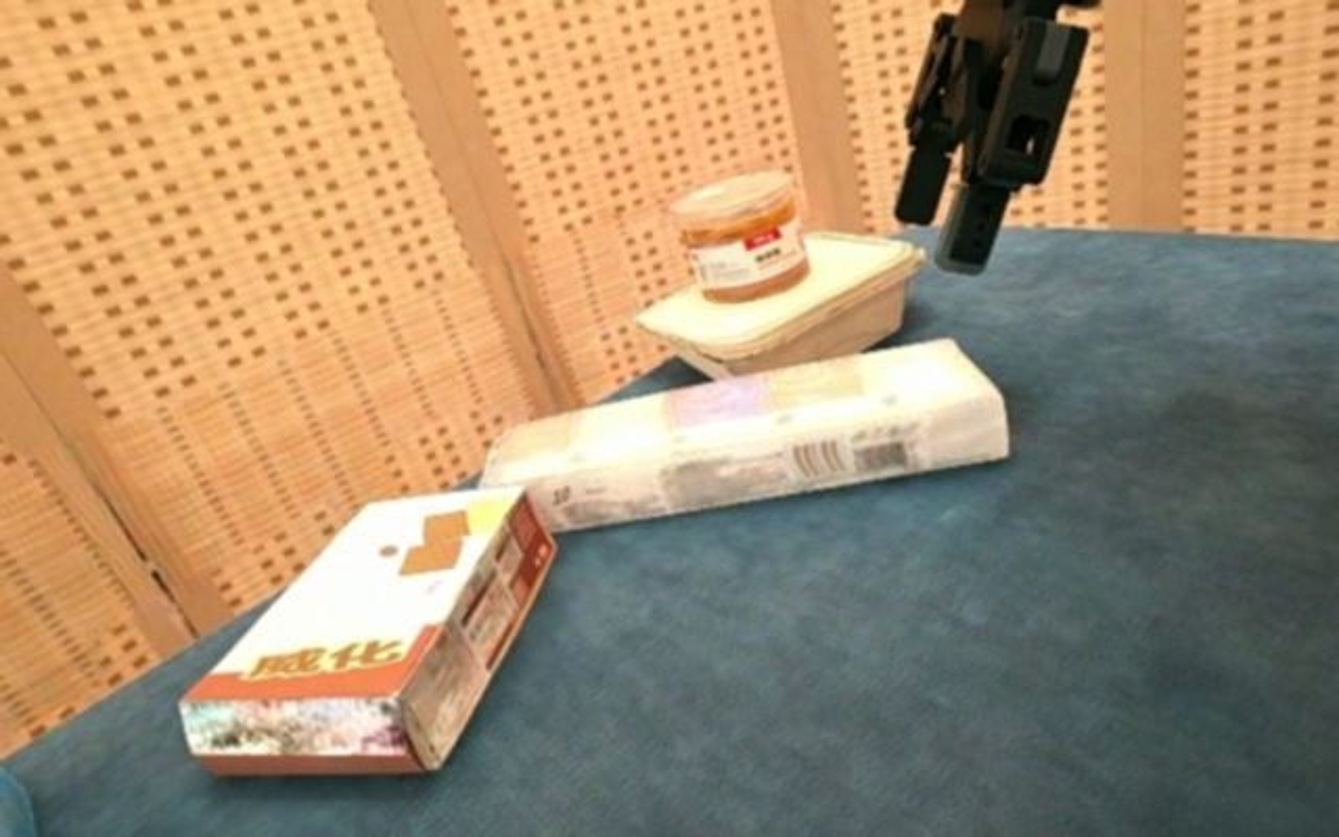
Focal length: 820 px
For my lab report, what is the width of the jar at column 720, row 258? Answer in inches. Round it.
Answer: 2 inches
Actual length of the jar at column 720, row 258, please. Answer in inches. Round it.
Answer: 3 inches
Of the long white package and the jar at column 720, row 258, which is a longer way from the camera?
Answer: the jar
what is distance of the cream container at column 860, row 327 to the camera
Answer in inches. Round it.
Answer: 23 inches
